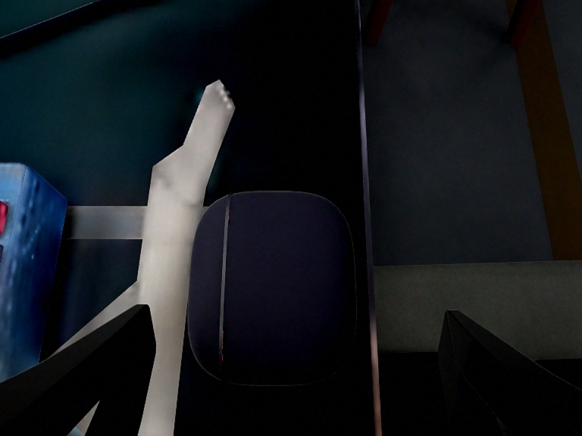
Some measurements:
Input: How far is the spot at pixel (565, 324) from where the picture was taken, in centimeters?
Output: Around 71.8cm.
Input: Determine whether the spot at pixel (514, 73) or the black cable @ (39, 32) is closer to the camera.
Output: It looks like the black cable @ (39, 32) is nearer.
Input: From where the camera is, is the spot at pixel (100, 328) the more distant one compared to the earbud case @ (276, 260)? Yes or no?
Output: no
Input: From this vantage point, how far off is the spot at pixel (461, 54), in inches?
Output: I'd say 44.0in.
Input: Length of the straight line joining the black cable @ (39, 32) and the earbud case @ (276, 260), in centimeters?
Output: 13.6cm
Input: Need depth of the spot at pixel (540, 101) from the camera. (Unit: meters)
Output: Estimated at 1.072m.
